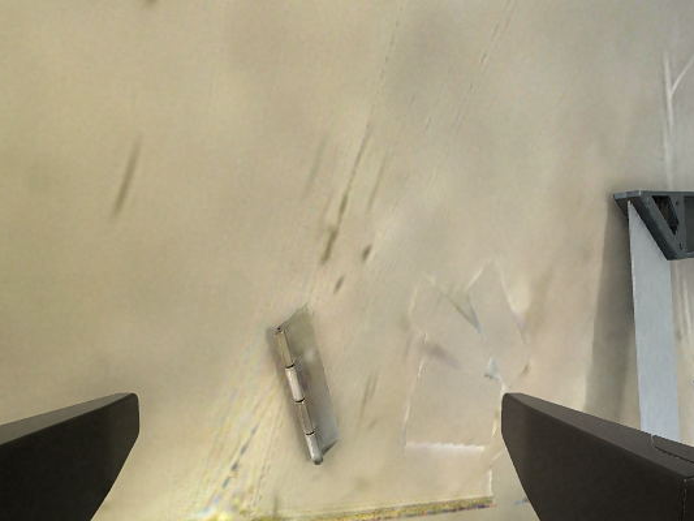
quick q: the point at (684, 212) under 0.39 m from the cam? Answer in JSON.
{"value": true}
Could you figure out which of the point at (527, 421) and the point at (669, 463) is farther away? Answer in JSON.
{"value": "point at (527, 421)"}
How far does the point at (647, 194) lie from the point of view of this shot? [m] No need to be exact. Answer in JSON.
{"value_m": 0.24}
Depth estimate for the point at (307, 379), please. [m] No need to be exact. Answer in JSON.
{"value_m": 0.16}
